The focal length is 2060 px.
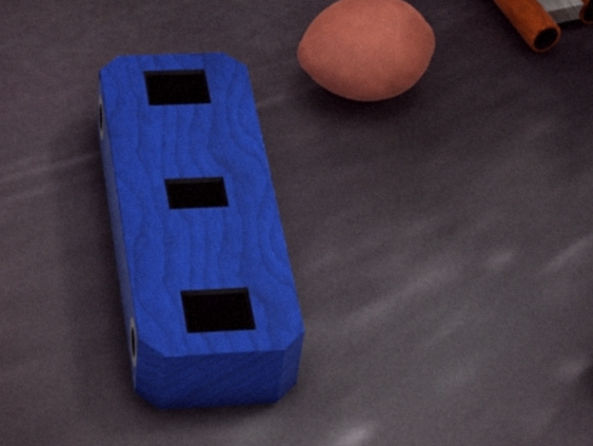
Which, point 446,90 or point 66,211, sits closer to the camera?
point 66,211

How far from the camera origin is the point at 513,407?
71.5 cm

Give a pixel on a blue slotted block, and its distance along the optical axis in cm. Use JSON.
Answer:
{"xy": [151, 115], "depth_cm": 75.8}

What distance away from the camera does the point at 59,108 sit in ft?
2.62

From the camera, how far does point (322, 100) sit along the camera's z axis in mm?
817

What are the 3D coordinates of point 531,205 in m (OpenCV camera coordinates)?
(0.090, -0.007, 0.787)

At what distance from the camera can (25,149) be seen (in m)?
0.78

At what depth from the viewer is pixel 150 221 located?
28.36 inches

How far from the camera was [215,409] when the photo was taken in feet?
2.30

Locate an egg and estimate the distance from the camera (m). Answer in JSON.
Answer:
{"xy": [348, 55], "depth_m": 0.790}

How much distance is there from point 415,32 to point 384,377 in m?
0.15

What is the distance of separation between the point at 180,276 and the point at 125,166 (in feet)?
0.18

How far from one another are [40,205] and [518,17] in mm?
219

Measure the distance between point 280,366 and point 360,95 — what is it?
0.15 metres

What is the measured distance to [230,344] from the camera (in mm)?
684

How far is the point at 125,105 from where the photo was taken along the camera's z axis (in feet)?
2.50

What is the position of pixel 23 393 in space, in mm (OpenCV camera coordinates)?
(-92, 58, 697)

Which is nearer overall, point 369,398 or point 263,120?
point 369,398

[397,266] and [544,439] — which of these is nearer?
[544,439]
